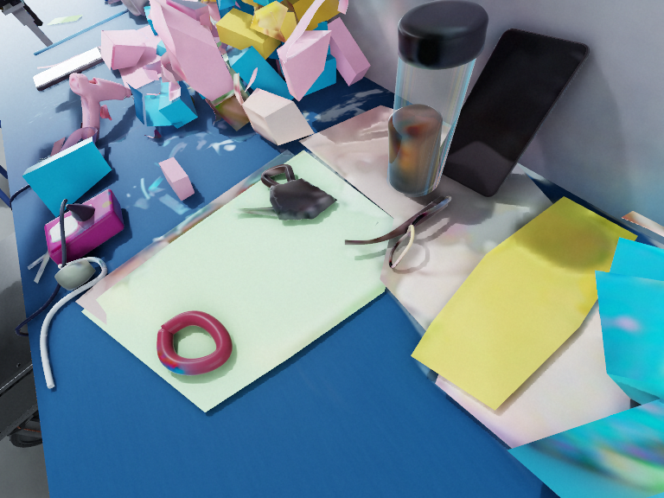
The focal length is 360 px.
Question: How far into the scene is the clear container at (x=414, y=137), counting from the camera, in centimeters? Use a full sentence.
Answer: The distance between the lens and the clear container at (x=414, y=137) is 35 cm.

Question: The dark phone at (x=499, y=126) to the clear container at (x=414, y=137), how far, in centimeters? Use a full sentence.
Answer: The Euclidean distance from the dark phone at (x=499, y=126) to the clear container at (x=414, y=137) measures 9 cm.

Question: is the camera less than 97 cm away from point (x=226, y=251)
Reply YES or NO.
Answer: YES

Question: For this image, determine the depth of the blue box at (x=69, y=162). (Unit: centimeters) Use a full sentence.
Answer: Looking through the camera, the blue box at (x=69, y=162) is about 53 cm away.

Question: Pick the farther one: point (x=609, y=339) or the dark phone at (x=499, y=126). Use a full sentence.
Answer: Of the two, point (x=609, y=339) and the dark phone at (x=499, y=126), the farther is the dark phone at (x=499, y=126).

